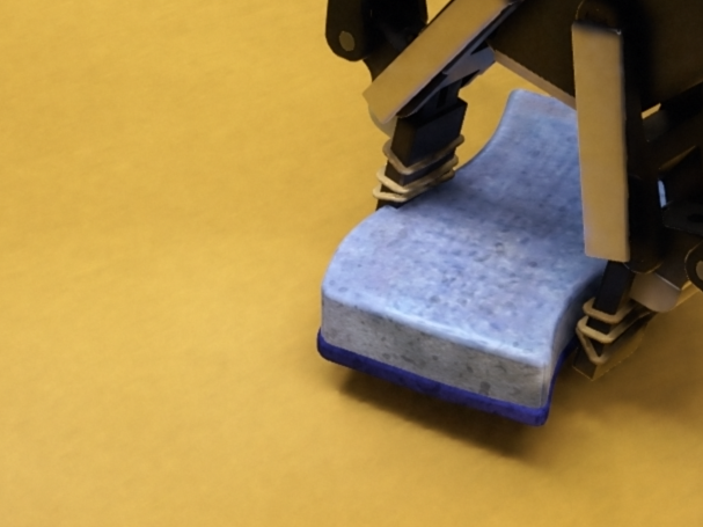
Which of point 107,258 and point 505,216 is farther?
point 107,258

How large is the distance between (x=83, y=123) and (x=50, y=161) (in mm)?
22

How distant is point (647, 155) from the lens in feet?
1.393

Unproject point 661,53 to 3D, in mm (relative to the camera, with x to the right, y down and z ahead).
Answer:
(69, -47, 413)

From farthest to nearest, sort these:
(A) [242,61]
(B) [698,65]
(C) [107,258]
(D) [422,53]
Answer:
(A) [242,61] → (C) [107,258] → (D) [422,53] → (B) [698,65]

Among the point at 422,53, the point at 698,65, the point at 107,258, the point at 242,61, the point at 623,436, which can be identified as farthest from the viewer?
the point at 242,61

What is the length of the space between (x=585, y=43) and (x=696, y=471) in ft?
0.398

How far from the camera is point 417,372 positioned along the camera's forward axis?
1.511ft

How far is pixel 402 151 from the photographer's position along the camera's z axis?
1.572ft

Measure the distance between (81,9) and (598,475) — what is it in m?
0.256

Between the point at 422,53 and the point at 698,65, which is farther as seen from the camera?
the point at 422,53

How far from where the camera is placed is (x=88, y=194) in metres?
0.542

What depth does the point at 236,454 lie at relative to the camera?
0.464 meters

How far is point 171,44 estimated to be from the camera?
605 mm

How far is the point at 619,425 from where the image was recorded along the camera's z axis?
0.480m

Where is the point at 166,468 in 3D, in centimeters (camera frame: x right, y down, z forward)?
(-4.6, 5.1, 45.9)

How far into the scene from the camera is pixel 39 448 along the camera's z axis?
462mm

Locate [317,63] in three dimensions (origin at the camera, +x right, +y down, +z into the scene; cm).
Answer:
(-1.1, -6.5, 60.2)

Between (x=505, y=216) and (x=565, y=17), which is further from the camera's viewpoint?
(x=505, y=216)

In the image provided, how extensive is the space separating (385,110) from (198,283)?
8.4 cm

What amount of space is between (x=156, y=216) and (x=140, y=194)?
0.038 feet

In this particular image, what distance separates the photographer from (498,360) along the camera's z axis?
44.4 centimetres

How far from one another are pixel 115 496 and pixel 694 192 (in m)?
0.159
